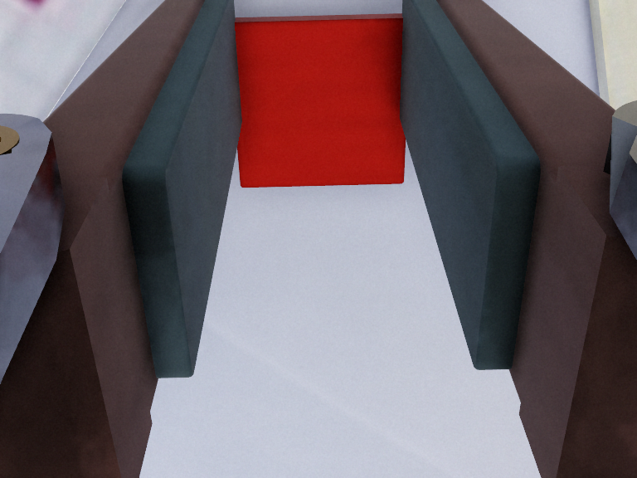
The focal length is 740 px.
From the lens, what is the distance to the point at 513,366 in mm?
61

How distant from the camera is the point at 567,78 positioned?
0.211 ft

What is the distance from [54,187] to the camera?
0.041 meters

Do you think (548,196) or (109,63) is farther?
(109,63)

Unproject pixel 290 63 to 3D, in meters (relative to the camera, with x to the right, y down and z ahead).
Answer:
(-0.004, -0.025, 0.106)

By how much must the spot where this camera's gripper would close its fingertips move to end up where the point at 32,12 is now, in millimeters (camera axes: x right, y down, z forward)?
(-49, -12, 19)

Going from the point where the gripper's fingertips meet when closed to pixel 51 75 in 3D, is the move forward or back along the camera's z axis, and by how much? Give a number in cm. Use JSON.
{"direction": "forward", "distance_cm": 2.5}

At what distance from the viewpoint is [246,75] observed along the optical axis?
107 mm

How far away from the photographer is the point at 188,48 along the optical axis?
7.7cm

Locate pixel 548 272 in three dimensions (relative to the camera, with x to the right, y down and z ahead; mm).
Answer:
(16, 2, 51)

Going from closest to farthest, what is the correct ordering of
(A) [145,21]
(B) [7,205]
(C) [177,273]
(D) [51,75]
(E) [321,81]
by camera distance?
1. (B) [7,205]
2. (C) [177,273]
3. (A) [145,21]
4. (E) [321,81]
5. (D) [51,75]

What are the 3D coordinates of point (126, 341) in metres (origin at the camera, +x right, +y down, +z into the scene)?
(-0.014, 0.007, 0.052)

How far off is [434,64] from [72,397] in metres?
0.051

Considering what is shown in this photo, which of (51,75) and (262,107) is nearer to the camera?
(262,107)

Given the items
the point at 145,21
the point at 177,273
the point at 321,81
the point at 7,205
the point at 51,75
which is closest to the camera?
the point at 7,205

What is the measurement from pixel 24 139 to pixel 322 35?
6.8cm

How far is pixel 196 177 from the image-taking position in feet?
0.219

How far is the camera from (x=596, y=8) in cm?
12.5

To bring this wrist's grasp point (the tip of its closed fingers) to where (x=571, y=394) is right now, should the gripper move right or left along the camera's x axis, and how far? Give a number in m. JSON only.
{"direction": "right", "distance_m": 0.016}

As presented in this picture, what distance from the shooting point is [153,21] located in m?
0.084

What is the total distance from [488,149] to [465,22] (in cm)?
3.1

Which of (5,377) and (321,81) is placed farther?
(321,81)

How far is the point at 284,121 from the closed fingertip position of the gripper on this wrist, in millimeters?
11

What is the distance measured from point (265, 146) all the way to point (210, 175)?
0.126 feet

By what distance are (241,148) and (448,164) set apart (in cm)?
4.8

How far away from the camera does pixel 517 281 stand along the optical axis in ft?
0.187
